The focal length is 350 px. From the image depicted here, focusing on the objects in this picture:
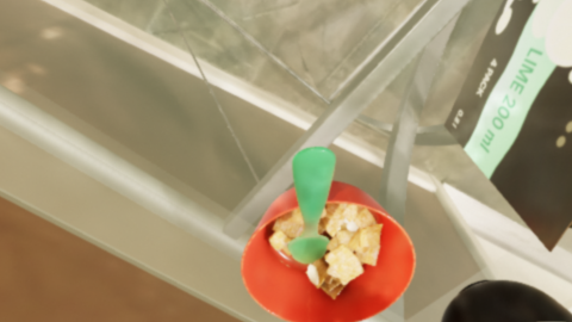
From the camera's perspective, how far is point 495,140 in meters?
0.19

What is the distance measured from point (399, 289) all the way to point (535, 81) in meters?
0.17

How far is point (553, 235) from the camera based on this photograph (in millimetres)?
147

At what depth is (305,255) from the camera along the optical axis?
0.972ft

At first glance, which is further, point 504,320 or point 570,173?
point 504,320

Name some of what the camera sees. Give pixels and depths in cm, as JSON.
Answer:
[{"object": "cereal square", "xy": [339, 260], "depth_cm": 27.4}, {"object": "green spoon", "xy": [319, 160], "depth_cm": 17.6}]

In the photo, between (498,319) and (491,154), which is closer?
(491,154)

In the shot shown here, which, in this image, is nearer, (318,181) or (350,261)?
(318,181)

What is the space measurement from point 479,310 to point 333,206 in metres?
0.14

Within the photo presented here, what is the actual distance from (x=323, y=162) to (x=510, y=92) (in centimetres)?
10.6

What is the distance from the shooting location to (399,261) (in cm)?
26.2

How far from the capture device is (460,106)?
0.735ft

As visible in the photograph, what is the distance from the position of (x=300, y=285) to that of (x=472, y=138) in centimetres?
17.6

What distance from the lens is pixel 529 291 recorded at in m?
0.28

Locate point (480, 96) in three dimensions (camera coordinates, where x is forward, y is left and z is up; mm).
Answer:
(205, -118, 39)

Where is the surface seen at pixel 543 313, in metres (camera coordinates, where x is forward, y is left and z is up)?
(0.257, -0.185, -0.107)

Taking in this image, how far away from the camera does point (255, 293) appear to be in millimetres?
266

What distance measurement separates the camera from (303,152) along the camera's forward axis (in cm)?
17.3
